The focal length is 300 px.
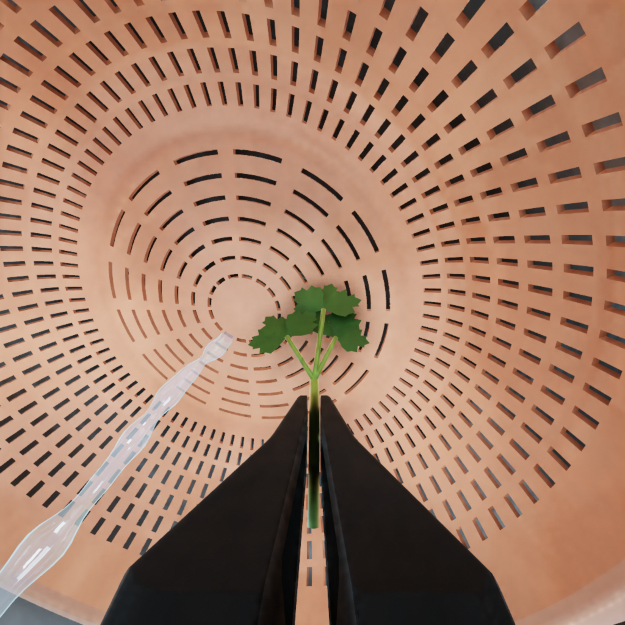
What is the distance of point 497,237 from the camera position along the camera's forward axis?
10.8cm

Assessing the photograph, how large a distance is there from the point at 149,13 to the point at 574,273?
0.499ft

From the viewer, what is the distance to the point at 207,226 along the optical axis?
14.4cm

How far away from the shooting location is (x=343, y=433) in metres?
0.081

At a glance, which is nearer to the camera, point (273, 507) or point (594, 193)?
point (273, 507)

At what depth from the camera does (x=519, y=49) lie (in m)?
0.067

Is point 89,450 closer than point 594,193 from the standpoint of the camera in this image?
No

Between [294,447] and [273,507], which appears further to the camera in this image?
[294,447]

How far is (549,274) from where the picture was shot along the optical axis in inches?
3.76

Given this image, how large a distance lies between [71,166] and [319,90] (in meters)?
0.113

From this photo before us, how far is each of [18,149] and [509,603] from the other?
277mm

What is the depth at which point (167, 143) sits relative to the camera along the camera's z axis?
0.131 m

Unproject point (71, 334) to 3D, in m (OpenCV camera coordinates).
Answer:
(-0.137, 0.013, 0.172)

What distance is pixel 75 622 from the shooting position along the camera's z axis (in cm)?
18.0

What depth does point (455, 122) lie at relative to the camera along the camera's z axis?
11.7 centimetres

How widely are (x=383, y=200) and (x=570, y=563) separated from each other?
0.453ft

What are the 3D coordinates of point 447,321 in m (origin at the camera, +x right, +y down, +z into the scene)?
(0.062, 0.004, 0.140)
